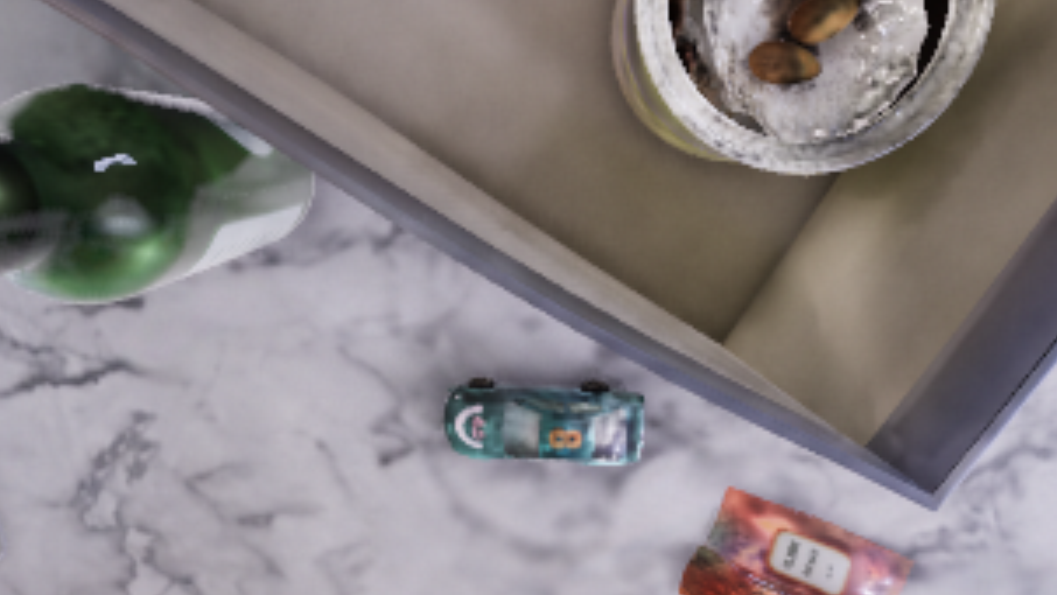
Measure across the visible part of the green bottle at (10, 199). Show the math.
Real size ≈ 3.6 cm
Edges: (0, 105), (20, 286)
Apparent size = √((20 − 0)² + (286 − 105)²) = 182 px
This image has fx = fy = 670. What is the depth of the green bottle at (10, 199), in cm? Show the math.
Distance from the camera = focal length × real size / apparent size = 670 × 3.6 / 182 = 13.3 cm
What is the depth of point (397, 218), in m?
0.120
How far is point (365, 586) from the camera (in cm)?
26.0
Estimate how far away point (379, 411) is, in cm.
25.0
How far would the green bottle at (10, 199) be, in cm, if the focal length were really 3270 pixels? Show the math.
Distance from the camera = focal length × real size / apparent size = 3270 × 3.6 / 182 = 64.7 cm
